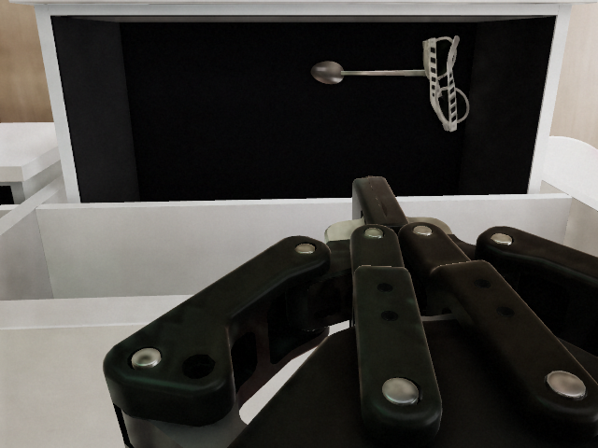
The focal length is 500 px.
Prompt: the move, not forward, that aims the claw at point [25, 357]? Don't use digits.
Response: Left by seventeen centimetres / down by twelve centimetres

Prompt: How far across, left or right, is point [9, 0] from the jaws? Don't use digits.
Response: Left by twenty-five centimetres

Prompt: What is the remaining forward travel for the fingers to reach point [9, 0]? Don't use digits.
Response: Thirty-two centimetres

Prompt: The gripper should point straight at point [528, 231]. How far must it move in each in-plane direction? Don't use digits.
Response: Right by twenty-two centimetres / down by seventeen centimetres

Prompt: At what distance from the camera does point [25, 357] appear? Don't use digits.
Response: Twenty-eight centimetres

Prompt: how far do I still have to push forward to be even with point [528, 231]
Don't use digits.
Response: Twenty-seven centimetres

